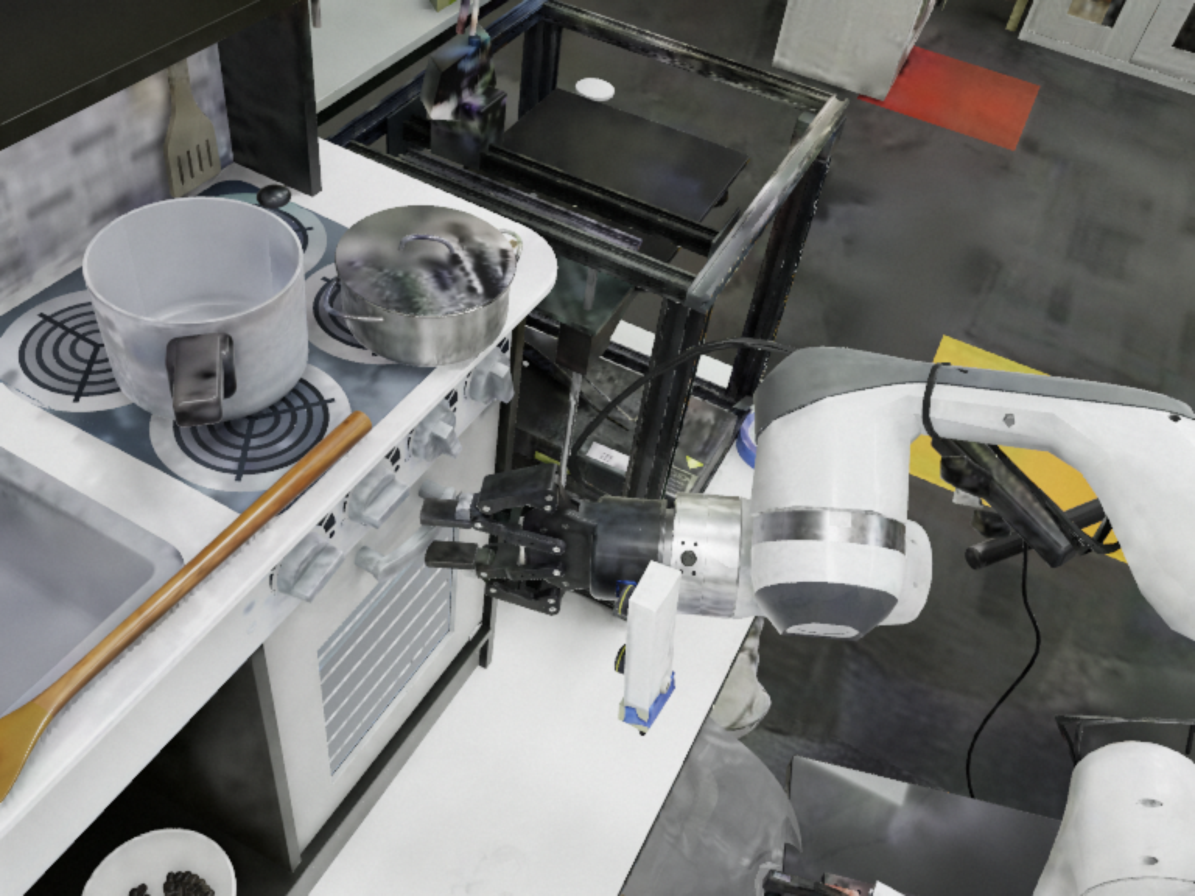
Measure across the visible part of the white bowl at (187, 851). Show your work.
Real size ≈ 9.9 cm
Edge pixels: (101, 861), (229, 861)
Apparent size = 229 - 101 = 128 px
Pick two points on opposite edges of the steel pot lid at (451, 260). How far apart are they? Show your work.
Real size ≈ 11.8 cm
Edge pixels: (336, 260), (515, 260)
Apparent size = 515 - 336 = 179 px
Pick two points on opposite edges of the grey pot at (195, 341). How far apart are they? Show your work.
Real size ≈ 11.8 cm
Edge pixels: (99, 329), (304, 289)
Apparent size = √((304 - 99)² + (329 - 289)²) = 209 px
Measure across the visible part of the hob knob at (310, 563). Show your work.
Real size ≈ 4.1 cm
Edge pixels: (286, 595), (328, 541)
Apparent size = √((328 - 286)² + (595 - 541)²) = 68 px
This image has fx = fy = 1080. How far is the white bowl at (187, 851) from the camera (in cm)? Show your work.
Depth = focal length × real size / apparent size = 1080 × 9.9 / 128 = 83.5 cm
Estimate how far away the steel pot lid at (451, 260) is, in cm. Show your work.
Depth = focal length × real size / apparent size = 1080 × 11.8 / 179 = 71.2 cm
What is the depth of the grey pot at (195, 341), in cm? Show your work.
Depth = focal length × real size / apparent size = 1080 × 11.8 / 209 = 61.0 cm
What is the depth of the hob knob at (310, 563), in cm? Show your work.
Depth = focal length × real size / apparent size = 1080 × 4.1 / 68 = 65.1 cm
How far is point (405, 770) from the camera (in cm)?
108.2
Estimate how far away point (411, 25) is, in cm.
116.5
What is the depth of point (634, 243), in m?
0.94
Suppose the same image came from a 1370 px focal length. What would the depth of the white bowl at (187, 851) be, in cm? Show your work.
Depth = focal length × real size / apparent size = 1370 × 9.9 / 128 = 106.0 cm
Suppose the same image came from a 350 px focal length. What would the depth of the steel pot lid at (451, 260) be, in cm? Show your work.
Depth = focal length × real size / apparent size = 350 × 11.8 / 179 = 23.1 cm
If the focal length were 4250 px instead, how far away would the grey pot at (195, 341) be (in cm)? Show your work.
Depth = focal length × real size / apparent size = 4250 × 11.8 / 209 = 240.0 cm
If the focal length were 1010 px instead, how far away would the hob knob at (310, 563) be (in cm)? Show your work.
Depth = focal length × real size / apparent size = 1010 × 4.1 / 68 = 60.9 cm
